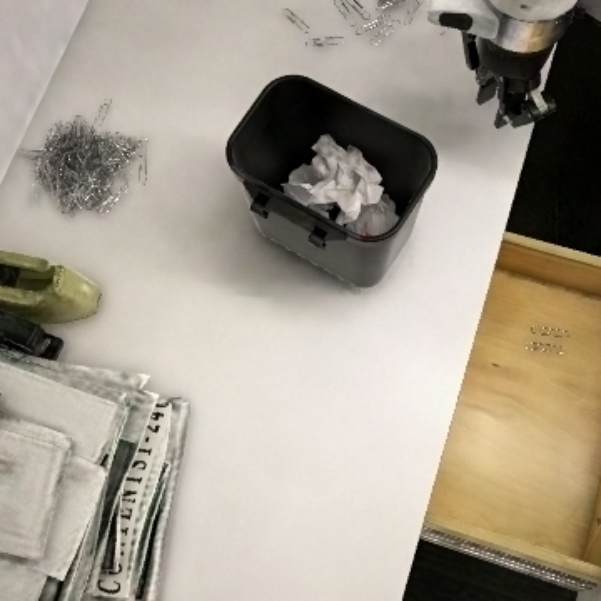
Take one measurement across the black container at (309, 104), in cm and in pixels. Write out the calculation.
True size ~ 19.8 cm
Opposite edges: (233, 131), (413, 223)
Size in pixels = sqrt((413 - 233)**2 + (223 - 131)**2) = 202 px
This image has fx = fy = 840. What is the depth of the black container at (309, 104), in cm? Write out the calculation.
Depth = focal length * true size / size in pixels = 840 * 19.8 / 202 = 82.3 cm
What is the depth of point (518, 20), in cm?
72.1
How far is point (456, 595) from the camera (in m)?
1.615
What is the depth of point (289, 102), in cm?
86.4
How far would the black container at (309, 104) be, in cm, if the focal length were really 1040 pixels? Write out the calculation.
Depth = focal length * true size / size in pixels = 1040 * 19.8 / 202 = 101.9 cm
